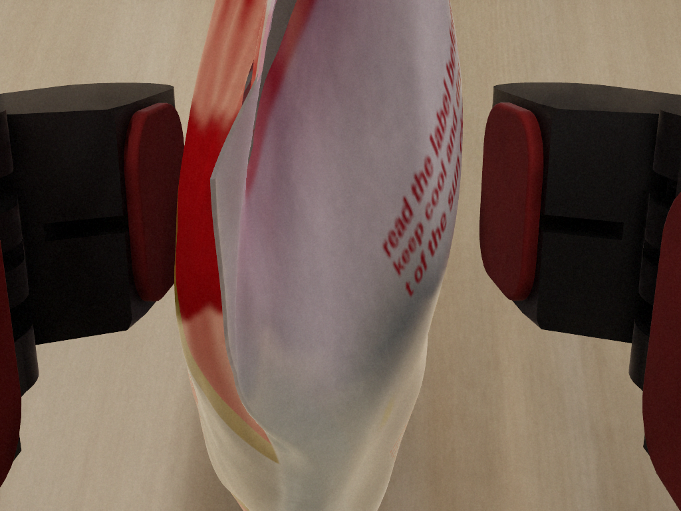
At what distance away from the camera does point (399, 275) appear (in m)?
0.106

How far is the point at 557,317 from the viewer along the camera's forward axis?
5.32 inches

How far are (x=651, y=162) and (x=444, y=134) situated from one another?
3.4 cm

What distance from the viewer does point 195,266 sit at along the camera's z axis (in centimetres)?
9.2

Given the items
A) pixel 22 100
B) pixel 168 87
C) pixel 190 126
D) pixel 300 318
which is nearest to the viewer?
pixel 300 318

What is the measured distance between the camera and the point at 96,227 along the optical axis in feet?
0.443

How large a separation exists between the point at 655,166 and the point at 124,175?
0.083 m

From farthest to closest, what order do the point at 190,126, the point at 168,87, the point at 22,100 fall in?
the point at 168,87
the point at 22,100
the point at 190,126

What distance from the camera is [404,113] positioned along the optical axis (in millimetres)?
107

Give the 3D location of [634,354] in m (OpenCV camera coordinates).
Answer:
(0.045, 0.015, 0.121)

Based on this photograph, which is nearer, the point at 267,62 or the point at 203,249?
the point at 203,249

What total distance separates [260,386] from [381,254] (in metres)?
0.034

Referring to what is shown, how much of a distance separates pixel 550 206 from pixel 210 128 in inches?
2.37

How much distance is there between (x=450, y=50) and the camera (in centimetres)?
12.0

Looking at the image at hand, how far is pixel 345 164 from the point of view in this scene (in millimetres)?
98

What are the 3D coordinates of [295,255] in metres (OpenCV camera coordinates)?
(-0.005, 0.000, 0.087)

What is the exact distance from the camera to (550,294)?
0.134m

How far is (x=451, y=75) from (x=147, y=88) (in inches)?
2.68

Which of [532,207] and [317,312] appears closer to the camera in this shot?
[317,312]

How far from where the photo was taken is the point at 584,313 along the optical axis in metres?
0.133

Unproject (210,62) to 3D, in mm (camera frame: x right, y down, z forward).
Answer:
(-19, -28, 113)

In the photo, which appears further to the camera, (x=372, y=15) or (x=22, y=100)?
(x=22, y=100)

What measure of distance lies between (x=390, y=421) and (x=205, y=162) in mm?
52
